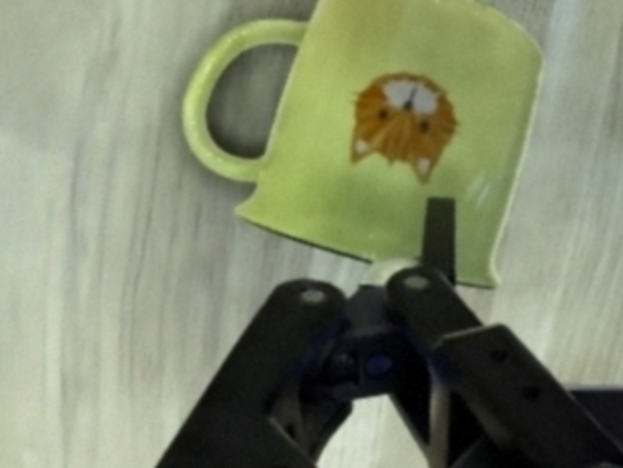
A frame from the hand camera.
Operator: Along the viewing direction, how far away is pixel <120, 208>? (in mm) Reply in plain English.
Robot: 249 mm.
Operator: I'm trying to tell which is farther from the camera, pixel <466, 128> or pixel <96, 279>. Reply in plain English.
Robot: Pixel <96, 279>.
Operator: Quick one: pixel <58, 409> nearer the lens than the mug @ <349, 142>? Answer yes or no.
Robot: no
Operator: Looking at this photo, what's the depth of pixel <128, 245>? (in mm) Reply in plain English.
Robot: I'd say 254 mm.
